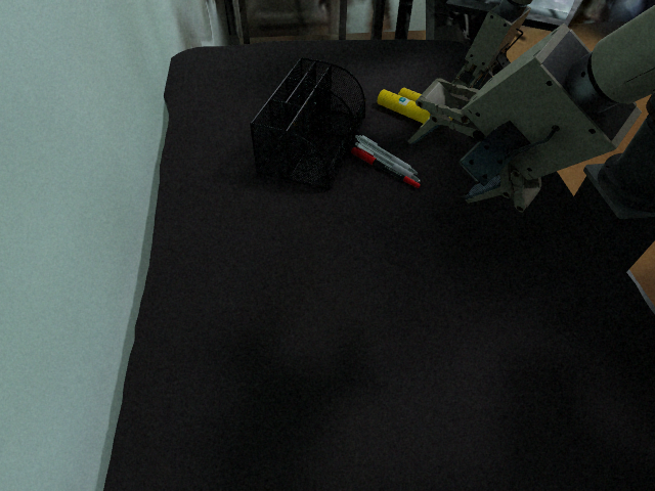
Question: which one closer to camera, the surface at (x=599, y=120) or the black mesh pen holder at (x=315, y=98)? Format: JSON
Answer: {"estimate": "surface at (x=599, y=120)"}

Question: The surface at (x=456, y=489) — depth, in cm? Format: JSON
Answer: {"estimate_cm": 46.0}

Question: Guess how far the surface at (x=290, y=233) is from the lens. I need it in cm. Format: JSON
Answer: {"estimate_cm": 68.2}

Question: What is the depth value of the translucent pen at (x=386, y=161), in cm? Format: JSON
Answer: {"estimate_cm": 77.9}

